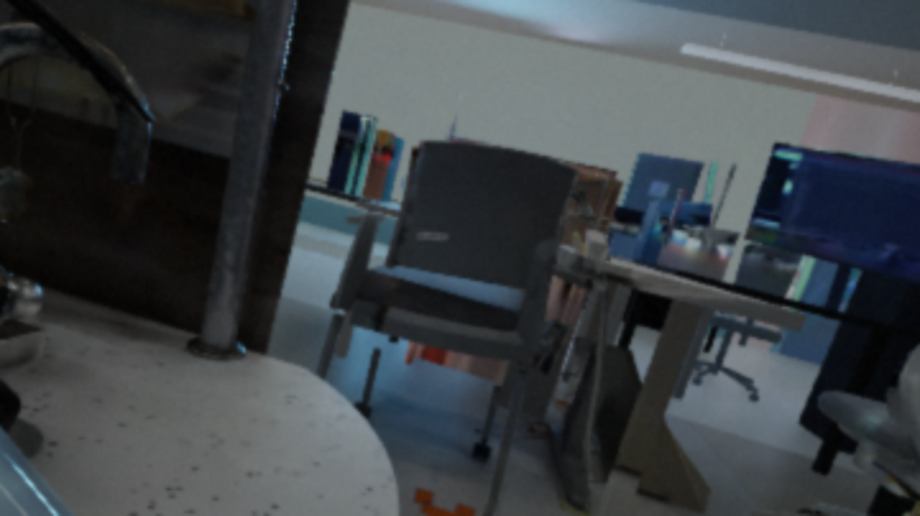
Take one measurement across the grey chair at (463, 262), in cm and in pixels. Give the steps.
Actual size ~ 41.0 cm
Endpoints: (443, 349), (492, 145)
Size in the image = sqrt((492 - 443)**2 + (349 - 145)**2) = 210 px
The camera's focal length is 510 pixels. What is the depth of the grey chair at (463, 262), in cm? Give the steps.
Depth = focal length * actual size / size in the image = 510 * 41.0 / 210 = 99.6 cm
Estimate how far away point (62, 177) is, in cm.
42.3
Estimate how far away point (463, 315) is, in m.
1.074
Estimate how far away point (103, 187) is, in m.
0.418
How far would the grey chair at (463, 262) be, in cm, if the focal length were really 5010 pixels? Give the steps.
Depth = focal length * actual size / size in the image = 5010 * 41.0 / 210 = 978.1 cm
